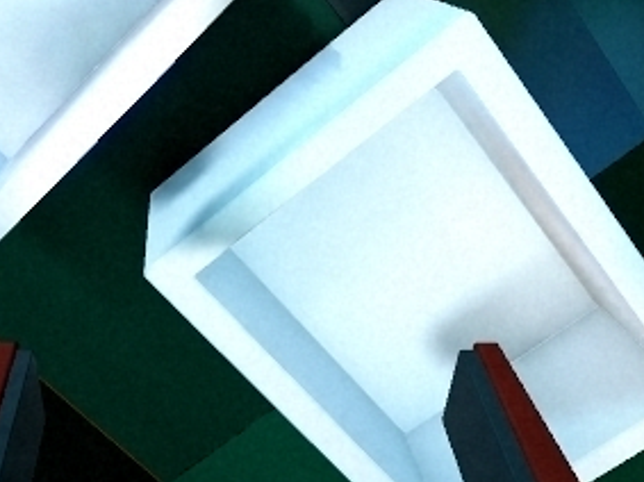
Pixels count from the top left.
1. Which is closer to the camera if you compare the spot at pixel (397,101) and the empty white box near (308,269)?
the spot at pixel (397,101)
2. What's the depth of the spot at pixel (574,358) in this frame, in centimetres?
approximately 50.3 centimetres
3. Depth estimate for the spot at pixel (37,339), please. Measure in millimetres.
approximately 479 millimetres
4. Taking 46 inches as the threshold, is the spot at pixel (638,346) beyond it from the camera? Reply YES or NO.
NO
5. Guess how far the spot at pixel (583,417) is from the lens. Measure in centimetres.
approximately 46.7 centimetres
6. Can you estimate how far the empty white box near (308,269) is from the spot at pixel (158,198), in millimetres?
approximately 106 millimetres
